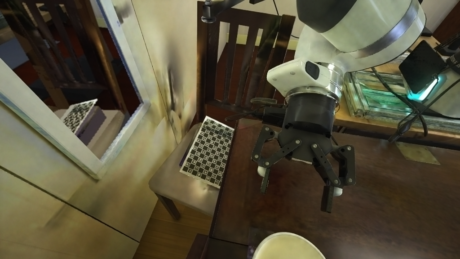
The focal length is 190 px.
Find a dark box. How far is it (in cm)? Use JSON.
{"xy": [183, 157], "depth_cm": 73.2}
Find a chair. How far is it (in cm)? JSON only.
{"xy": [185, 188], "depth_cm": 71.4}
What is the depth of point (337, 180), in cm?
26.7
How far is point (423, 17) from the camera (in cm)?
23.8
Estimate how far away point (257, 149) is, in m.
0.292
